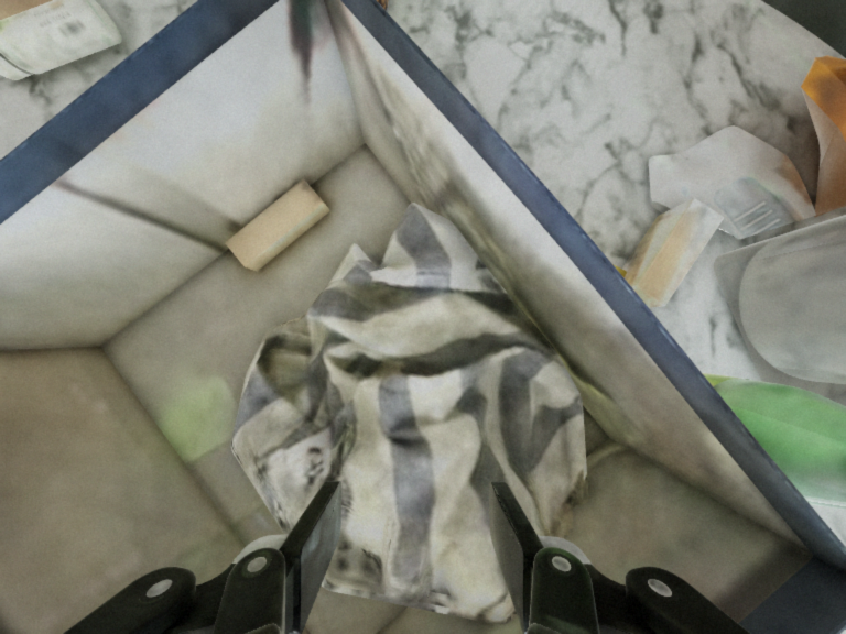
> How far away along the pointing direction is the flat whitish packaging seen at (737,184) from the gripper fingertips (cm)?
8.3
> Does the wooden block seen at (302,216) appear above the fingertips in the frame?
yes
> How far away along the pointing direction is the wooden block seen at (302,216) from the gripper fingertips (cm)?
8.1
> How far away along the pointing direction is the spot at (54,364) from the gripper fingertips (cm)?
6.6
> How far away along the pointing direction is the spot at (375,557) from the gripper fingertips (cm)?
6.1
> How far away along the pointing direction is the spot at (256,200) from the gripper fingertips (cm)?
7.5
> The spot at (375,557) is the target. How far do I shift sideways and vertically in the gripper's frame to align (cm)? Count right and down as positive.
[-2.7, 7.1]
